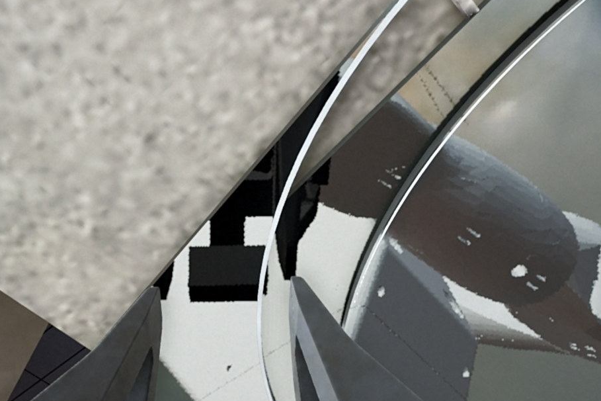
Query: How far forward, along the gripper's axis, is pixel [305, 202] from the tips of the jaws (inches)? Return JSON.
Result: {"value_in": 0.3}
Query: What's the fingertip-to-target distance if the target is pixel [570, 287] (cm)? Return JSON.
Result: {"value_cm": 9.8}
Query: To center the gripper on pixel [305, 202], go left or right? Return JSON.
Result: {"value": "right"}
